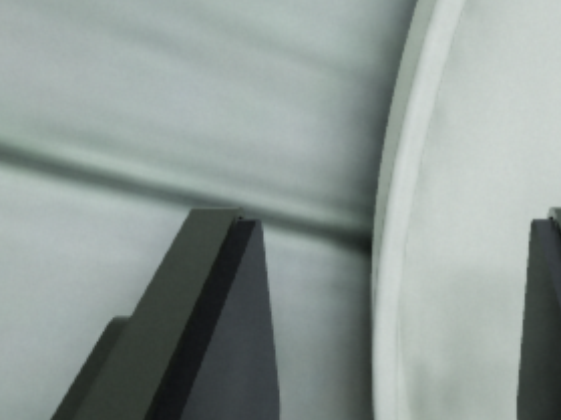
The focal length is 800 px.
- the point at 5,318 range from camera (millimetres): 100
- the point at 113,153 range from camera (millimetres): 95
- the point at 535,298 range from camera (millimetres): 82
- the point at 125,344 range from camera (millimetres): 67
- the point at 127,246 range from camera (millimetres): 100
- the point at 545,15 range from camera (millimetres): 98
